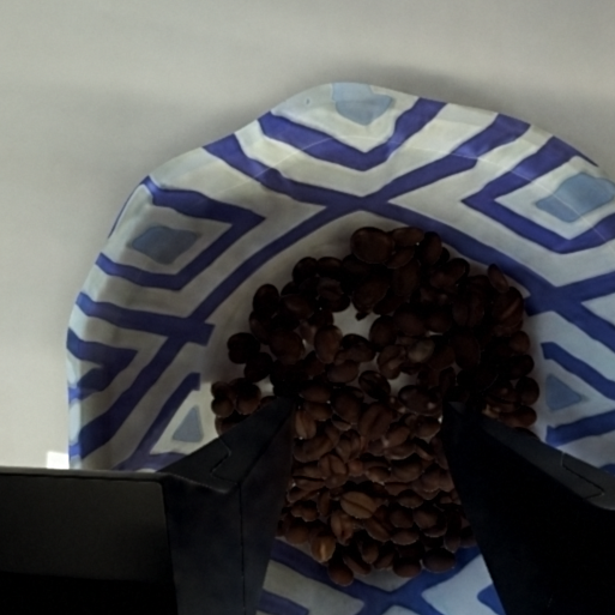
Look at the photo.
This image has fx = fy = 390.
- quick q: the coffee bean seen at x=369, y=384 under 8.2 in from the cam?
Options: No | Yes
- Yes
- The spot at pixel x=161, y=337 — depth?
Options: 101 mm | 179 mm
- 101 mm
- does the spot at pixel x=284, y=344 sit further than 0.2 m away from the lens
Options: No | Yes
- No
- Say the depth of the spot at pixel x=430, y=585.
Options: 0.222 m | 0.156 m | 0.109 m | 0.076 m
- 0.109 m
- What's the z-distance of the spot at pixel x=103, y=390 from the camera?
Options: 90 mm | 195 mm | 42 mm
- 90 mm
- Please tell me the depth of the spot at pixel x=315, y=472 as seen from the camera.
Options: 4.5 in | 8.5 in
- 4.5 in
